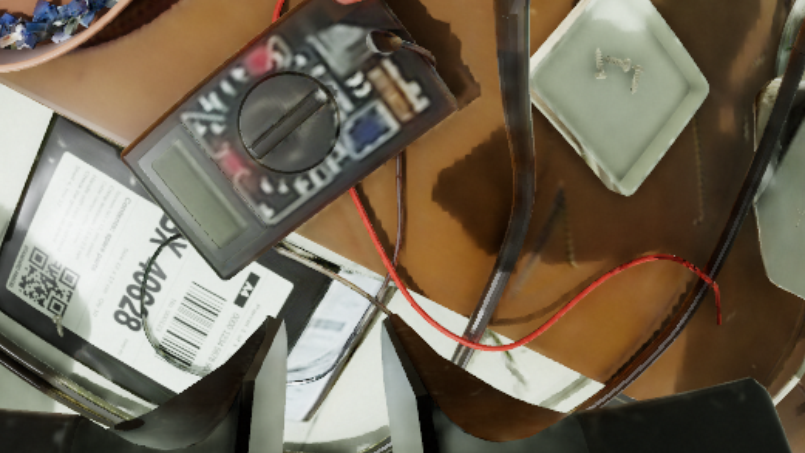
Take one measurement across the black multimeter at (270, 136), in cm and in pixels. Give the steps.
Physical size ≈ 12.3 cm
Edges: (167, 214), (409, 32)
Size in the image = √((409 − 167)² + (214 − 32)²) = 303 px
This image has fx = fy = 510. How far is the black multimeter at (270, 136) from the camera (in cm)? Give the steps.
Distance from the camera = focal length × physical size ÷ size in the image = 510 × 12.3 ÷ 303 = 20.7 cm
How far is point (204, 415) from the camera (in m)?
0.078
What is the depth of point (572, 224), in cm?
23.6
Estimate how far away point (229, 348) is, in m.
0.280
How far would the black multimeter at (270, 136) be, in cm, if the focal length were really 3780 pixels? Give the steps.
Distance from the camera = focal length × physical size ÷ size in the image = 3780 × 12.3 ÷ 303 = 153.4 cm
